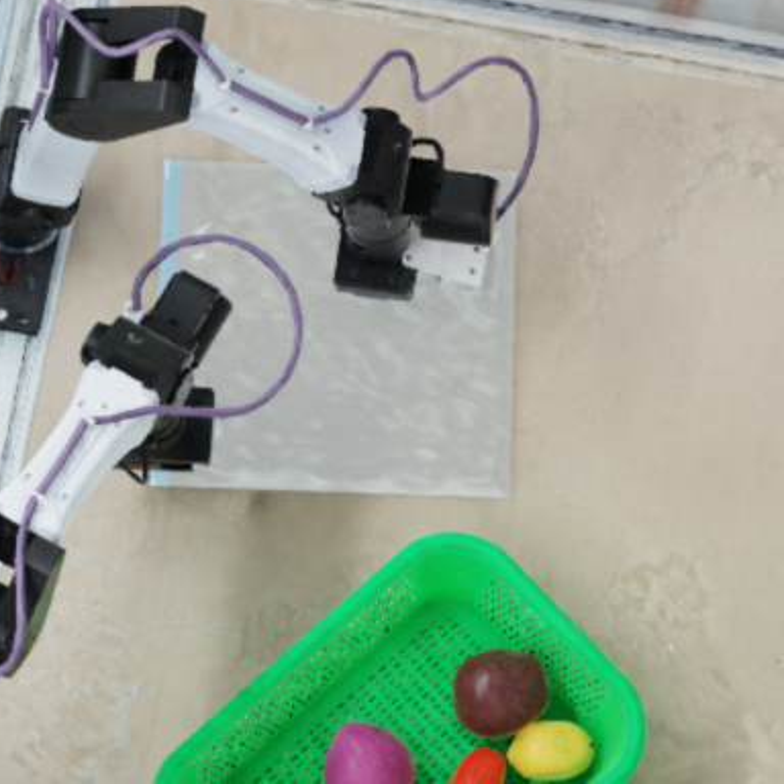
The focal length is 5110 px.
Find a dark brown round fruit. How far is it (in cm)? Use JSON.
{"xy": [503, 674], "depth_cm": 418.8}
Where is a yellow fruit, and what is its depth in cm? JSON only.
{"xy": [552, 760], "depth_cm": 418.9}
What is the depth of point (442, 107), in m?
4.428
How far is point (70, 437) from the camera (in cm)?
395.4
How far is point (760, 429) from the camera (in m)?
4.334
